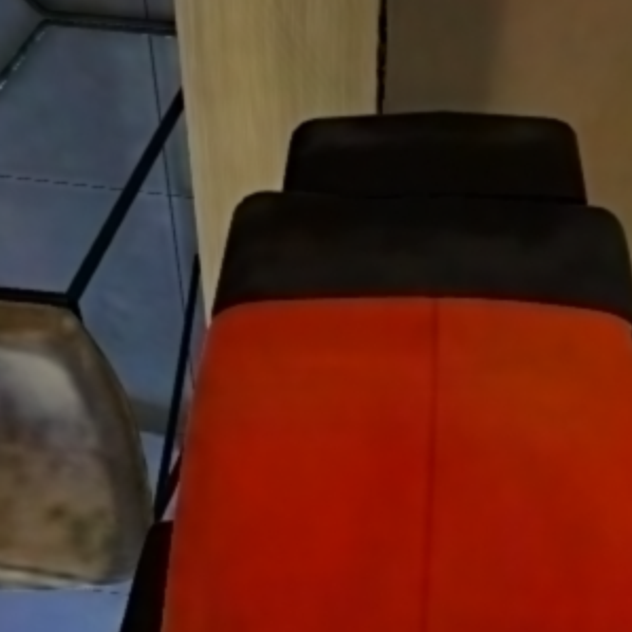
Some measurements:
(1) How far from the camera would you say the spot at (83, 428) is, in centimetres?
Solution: 123.7
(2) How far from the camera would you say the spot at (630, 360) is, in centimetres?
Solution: 11.0
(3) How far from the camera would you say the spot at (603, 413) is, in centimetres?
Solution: 10.4
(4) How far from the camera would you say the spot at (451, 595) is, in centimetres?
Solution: 9.8
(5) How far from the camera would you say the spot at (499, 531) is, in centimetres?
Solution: 10.0
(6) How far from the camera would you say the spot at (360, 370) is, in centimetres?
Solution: 11.0
